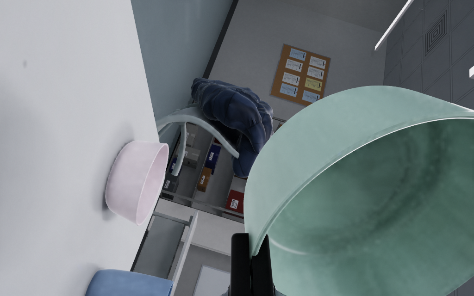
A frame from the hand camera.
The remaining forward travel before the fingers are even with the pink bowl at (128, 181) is 23.0 cm.
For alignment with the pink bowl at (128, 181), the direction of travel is left.
